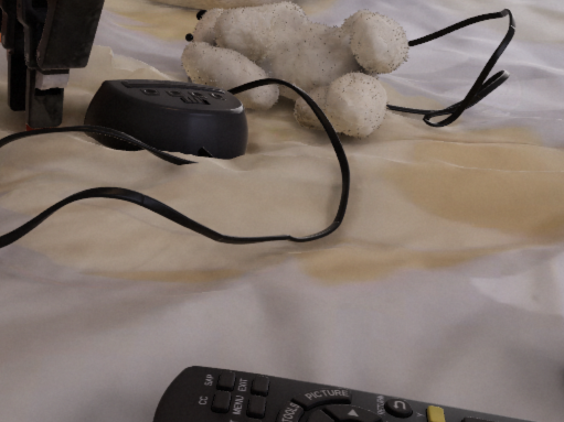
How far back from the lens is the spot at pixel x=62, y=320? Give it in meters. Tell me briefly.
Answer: Roughly 0.314 m.
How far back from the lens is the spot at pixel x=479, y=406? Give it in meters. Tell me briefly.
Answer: Roughly 0.316 m.
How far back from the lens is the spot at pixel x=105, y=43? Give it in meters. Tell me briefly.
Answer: Roughly 0.756 m.
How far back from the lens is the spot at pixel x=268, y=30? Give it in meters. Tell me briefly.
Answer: Roughly 0.615 m.
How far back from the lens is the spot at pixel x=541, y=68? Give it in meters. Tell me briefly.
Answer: Roughly 0.864 m.
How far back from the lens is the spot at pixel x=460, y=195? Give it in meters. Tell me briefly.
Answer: Roughly 0.507 m.
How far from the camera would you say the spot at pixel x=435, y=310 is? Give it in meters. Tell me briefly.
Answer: Maybe 0.377 m.
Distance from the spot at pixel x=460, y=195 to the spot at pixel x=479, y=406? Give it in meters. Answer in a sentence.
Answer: My estimate is 0.209 m.
